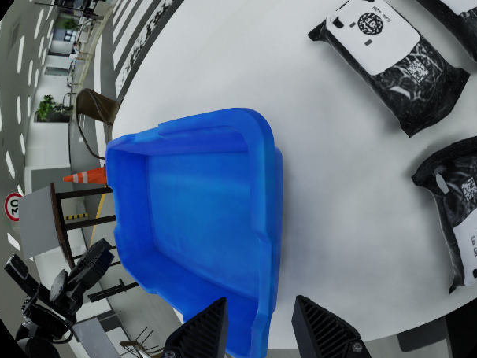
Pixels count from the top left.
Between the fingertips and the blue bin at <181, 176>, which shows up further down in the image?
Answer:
The fingertips
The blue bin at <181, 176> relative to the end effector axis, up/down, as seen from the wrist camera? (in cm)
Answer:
5.3 centimetres up
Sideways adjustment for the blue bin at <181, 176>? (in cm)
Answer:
10.4 centimetres left
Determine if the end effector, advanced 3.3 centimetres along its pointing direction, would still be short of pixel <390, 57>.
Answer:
Nope
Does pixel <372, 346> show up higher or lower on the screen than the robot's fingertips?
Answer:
Lower
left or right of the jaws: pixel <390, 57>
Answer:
Right
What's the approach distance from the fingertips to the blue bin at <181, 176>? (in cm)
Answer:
18.3 centimetres
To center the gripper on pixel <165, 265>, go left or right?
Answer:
Left
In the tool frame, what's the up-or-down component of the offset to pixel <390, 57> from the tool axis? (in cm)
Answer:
16.3 centimetres up
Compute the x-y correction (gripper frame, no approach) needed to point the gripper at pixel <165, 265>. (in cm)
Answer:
15.0 centimetres left and 10.5 centimetres down
